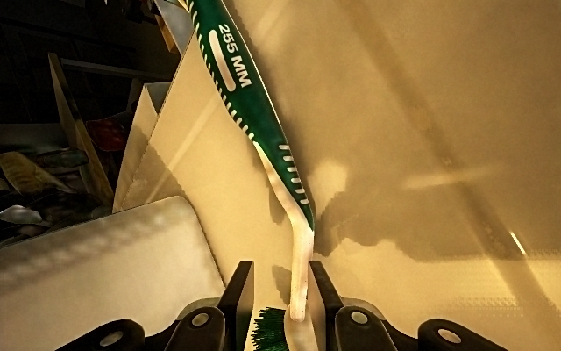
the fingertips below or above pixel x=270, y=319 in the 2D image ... above
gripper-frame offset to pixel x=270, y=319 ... 0.2 inches left / 1.3 inches down / 0.8 inches forward
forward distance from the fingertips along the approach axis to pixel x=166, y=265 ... 2.8 inches
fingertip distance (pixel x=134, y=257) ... 5.1 inches
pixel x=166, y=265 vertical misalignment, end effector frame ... 0.9 inches down
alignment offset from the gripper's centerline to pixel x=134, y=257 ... 4.6 inches left / 0.5 inches down
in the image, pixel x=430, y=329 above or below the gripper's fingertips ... below
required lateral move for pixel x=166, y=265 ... left
